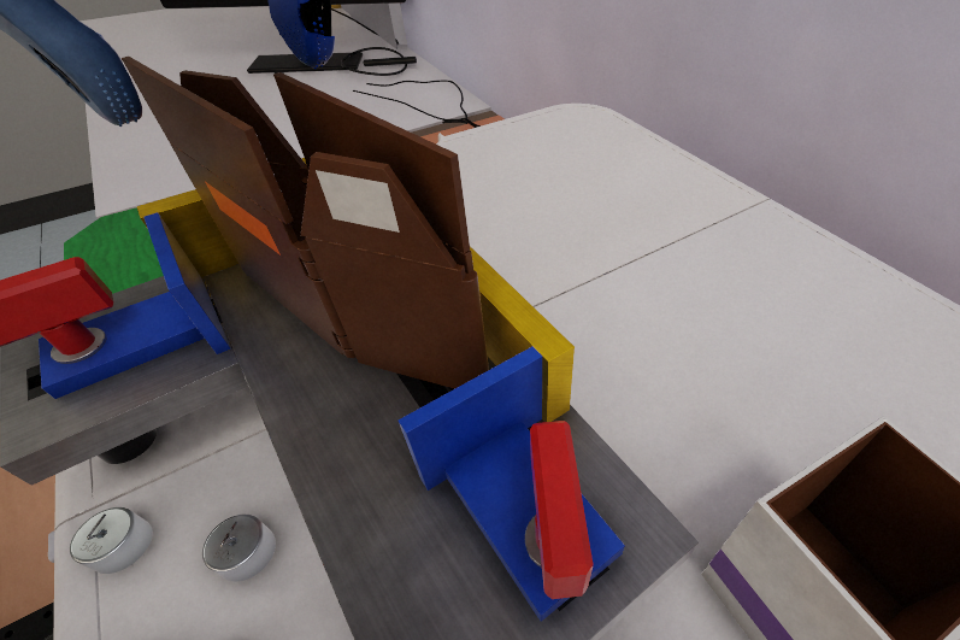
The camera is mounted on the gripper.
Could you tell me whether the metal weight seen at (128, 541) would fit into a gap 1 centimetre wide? No.
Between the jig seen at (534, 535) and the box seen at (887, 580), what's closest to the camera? The jig.
